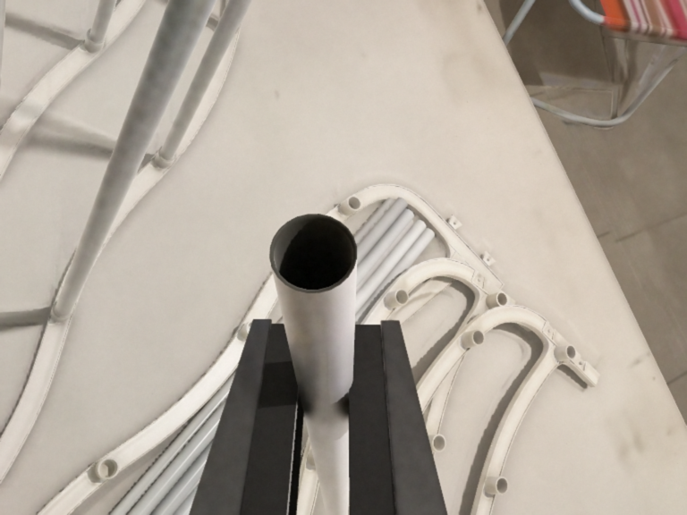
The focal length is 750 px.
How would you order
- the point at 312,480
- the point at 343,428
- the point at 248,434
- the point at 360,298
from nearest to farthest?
the point at 248,434
the point at 343,428
the point at 312,480
the point at 360,298

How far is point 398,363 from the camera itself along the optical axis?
0.526ft

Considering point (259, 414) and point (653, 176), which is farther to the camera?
point (653, 176)

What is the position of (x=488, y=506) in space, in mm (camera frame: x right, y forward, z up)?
(124, 641, -213)

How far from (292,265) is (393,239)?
56.4 cm

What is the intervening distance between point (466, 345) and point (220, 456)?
1.773 ft

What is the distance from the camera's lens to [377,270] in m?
0.673

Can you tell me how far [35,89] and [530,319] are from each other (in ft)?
1.557

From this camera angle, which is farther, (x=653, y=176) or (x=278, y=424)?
(x=653, y=176)

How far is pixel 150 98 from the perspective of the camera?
0.247 meters

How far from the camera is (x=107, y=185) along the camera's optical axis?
0.318 meters

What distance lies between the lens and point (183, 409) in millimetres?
573

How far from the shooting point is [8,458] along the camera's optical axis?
20.32 inches

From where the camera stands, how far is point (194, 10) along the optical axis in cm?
20.2

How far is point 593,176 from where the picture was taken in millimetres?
1889

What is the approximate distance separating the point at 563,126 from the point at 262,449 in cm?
188.1

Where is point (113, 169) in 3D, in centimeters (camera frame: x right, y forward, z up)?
(-9.3, 30.4, 3.6)

